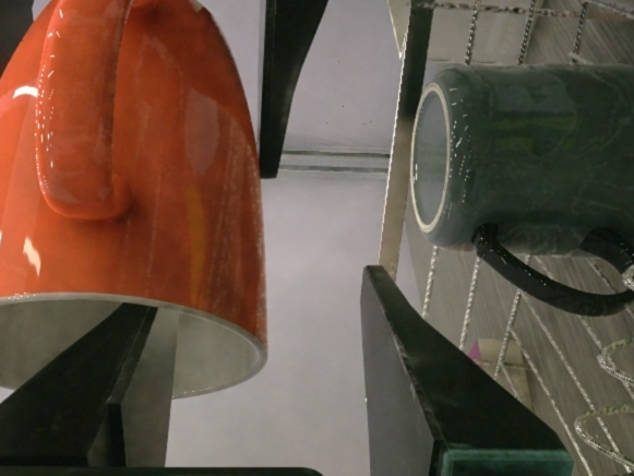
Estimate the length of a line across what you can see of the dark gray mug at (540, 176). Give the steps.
Physical size ≈ 10.3 cm
Edges: (540, 64), (540, 301)
Size in the image = 301 - 64 = 237 px
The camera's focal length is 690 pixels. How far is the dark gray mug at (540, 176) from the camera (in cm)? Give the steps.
Distance from the camera = focal length * physical size / size in the image = 690 * 10.3 / 237 = 30.0 cm
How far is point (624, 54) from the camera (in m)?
0.374
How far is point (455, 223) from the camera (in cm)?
29.7
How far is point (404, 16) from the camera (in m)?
0.551
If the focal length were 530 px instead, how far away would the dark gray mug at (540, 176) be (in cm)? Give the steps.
Distance from the camera = focal length * physical size / size in the image = 530 * 10.3 / 237 = 23.0 cm
